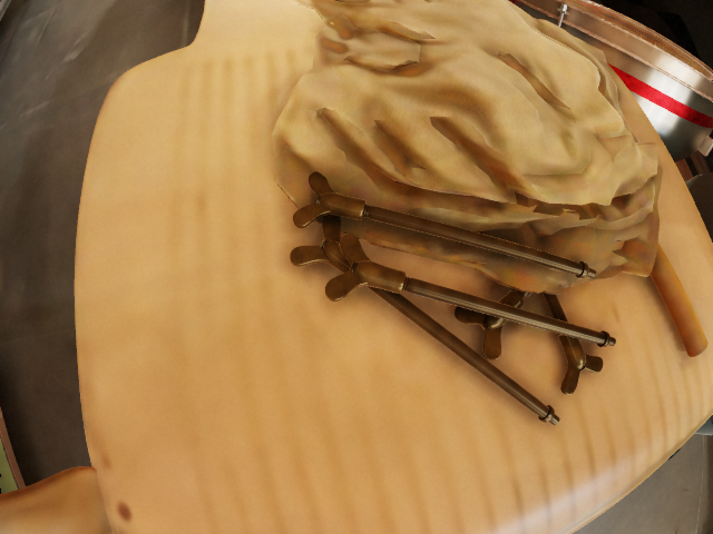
[request] Please report the distance between the lens and the orange-brown stick at 680,310. [metres] Answer in JSON.
[reply] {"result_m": 0.15}
[request] distance camera the dark metal fastener at 332,225
[metres] Answer in JSON.
[reply] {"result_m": 0.16}
[request] In this picture, how far from the camera is the dark tension rod at 509,385 (metres)? Answer in JSON.
[reply] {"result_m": 0.14}
[request] Is the spot at pixel 652,71 more remote from the camera than the spot at pixel 326,56? Answer in JSON.
[reply] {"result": true}
[request] Find the depth of the spot at pixel 523,507. [metres] Answer in JSON.
[reply] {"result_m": 0.13}
[request] Farther one, the spot at pixel 399,455 or the spot at pixel 22,210? Answer in JSON.
[reply] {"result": "spot at pixel 22,210"}
[request] Give me the depth of the spot at pixel 382,268. [metres] Answer in JSON.
[reply] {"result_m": 0.14}
